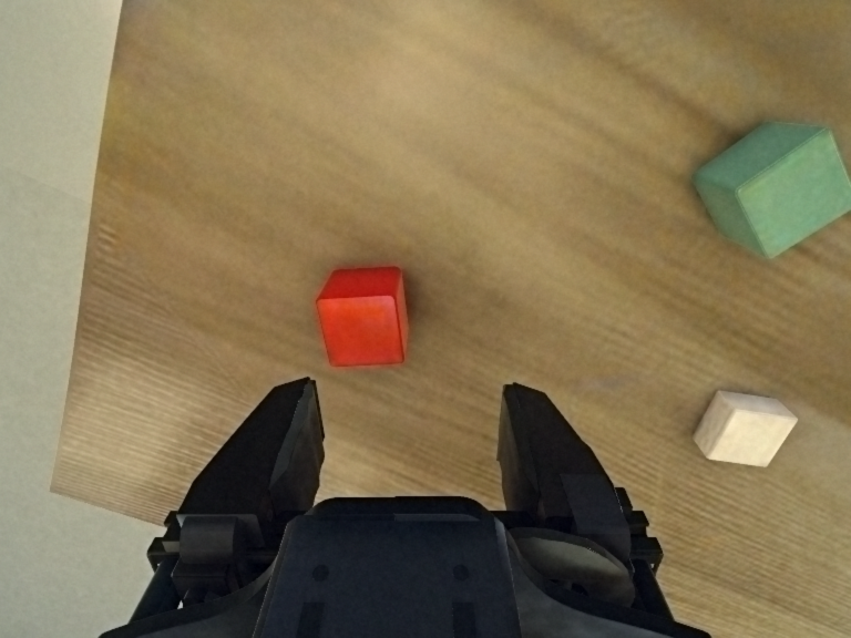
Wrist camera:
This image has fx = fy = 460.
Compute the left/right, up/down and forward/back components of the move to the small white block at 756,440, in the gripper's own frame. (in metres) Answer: The gripper should go 0.154 metres to the right, 0.060 metres down and 0.053 metres forward.
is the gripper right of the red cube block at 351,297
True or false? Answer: true
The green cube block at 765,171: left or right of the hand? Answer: Easy: right.
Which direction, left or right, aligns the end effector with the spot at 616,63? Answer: From what I can see, right.
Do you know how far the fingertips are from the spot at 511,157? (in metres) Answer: About 0.101 metres from the spot at 511,157.
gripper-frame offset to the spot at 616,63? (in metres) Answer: Measured from the fingertips in the gripper's frame, the spot at 616,63 lies 0.069 metres to the right, 0.090 metres up and 0.073 metres forward.
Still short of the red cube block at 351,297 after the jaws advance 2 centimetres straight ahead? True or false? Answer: true
